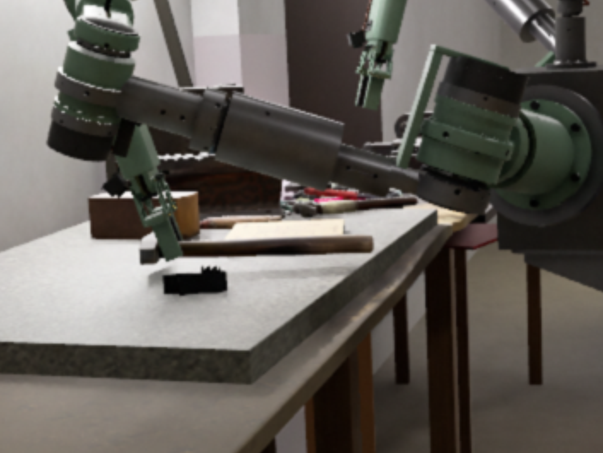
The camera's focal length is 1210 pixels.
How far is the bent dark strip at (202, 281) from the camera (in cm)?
141.2
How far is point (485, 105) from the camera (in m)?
1.21
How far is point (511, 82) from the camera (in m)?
1.22
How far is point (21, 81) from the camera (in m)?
2.03
